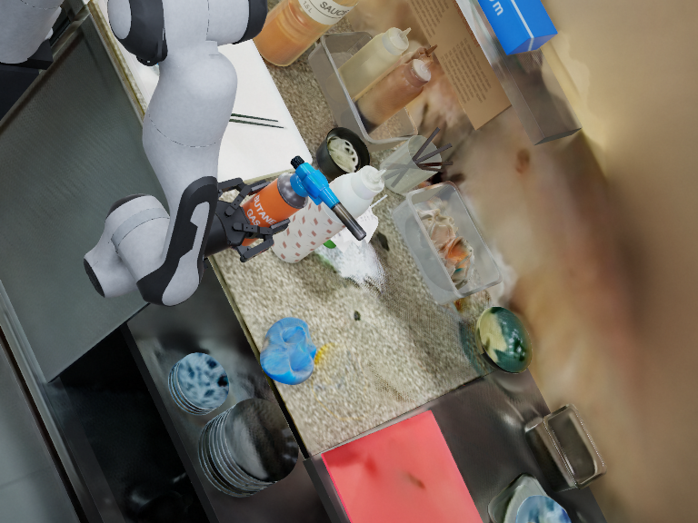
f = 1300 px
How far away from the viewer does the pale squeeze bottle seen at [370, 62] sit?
Approximately 8.2 feet
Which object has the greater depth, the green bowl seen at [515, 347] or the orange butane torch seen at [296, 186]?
The green bowl
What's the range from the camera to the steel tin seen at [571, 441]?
Approximately 8.4 feet
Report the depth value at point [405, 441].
Approximately 7.6 feet
